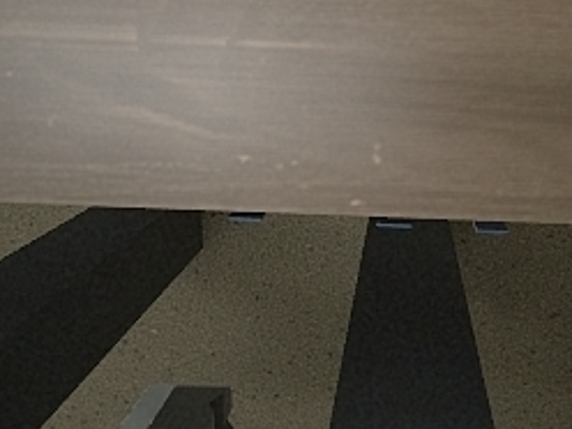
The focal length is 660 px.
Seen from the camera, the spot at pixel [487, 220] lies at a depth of 0.425 meters.
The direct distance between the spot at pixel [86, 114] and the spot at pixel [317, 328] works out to 1.095 meters.
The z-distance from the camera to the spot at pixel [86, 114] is 0.452 meters.
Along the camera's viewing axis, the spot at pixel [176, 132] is 0.446 meters out.
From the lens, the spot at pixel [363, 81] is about 0.414 meters away.
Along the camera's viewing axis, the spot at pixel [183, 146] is 0.447 meters out.
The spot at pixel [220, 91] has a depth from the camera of 0.433 meters.
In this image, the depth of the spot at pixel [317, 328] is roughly 1.483 meters.
